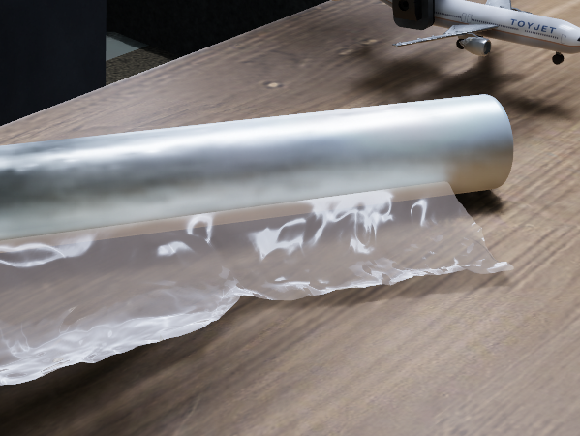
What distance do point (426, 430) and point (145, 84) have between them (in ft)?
1.130

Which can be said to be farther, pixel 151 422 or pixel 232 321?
pixel 232 321

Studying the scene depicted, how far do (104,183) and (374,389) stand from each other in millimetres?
150

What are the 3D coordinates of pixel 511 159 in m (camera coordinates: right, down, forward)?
(0.100, -0.026, 0.774)

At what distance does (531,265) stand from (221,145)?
0.462 ft

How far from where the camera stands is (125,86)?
2.926 feet

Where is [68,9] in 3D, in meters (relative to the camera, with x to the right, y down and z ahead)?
(-0.153, -0.144, 1.185)

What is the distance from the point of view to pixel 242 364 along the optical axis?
2.110ft

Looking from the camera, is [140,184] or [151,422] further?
[140,184]

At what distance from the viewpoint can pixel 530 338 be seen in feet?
2.208

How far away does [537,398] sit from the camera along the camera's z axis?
0.632 metres

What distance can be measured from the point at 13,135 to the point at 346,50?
0.713ft

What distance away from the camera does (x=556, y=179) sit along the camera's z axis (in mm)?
813

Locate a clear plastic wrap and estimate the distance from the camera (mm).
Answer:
[172,290], 683 mm

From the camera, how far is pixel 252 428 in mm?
604

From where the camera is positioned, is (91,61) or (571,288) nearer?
(571,288)

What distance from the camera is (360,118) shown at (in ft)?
2.472

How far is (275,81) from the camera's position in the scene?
909mm
